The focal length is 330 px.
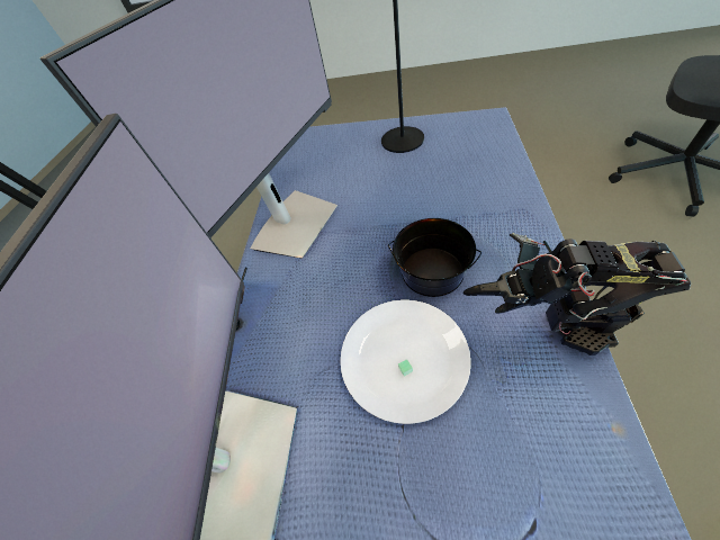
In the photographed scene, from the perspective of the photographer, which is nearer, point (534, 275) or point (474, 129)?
point (534, 275)

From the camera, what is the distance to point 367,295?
754mm

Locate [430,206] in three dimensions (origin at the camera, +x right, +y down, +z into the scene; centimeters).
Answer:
(18.8, -17.0, 89.3)

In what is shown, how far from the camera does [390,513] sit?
511 millimetres

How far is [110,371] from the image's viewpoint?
11.91 inches

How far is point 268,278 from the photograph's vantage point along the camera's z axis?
2.713 ft

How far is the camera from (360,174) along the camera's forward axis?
40.10 inches

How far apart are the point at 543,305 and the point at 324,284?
472 millimetres

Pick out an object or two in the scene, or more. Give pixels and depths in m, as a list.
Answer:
- white plate (390, 393): 0.616 m
- black pot (420, 261): 0.785 m

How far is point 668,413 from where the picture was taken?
115.1cm

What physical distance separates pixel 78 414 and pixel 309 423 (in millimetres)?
401

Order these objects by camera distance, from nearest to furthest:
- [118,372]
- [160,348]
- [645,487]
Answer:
[118,372], [160,348], [645,487]

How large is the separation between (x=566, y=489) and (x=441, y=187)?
712mm

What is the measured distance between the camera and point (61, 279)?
0.269 meters

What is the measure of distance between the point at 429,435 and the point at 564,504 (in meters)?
0.206

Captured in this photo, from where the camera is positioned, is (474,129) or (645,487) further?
(474,129)

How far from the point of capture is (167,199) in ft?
1.385

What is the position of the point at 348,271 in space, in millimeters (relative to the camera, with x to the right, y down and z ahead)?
(-28, 4, 802)
